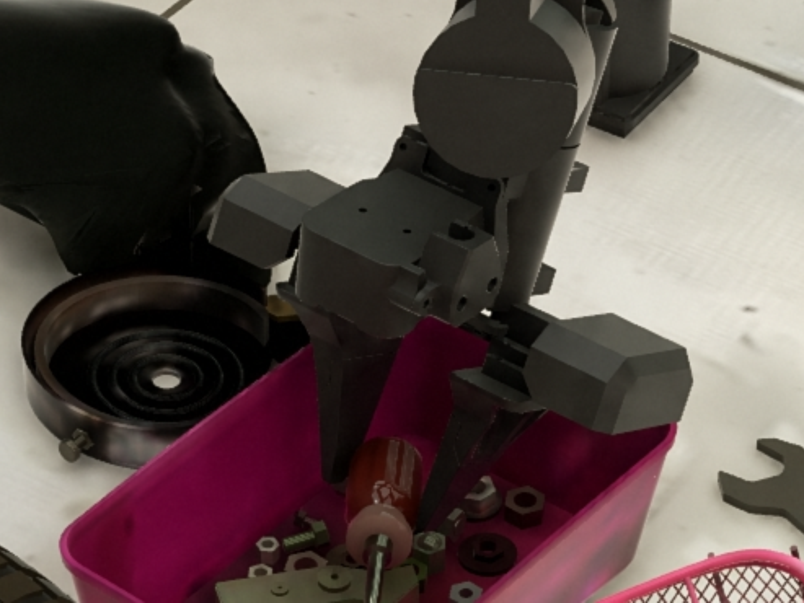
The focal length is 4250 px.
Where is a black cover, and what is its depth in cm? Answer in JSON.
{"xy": [95, 139], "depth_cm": 171.8}
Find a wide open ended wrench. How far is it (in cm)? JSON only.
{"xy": [799, 494], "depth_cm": 165.6}
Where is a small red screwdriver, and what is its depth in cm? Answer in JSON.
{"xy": [398, 470], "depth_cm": 158.1}
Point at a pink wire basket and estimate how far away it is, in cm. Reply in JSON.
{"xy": [641, 590], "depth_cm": 135.9}
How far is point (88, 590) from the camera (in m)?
1.530
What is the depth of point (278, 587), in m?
1.593
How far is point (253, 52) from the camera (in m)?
1.900
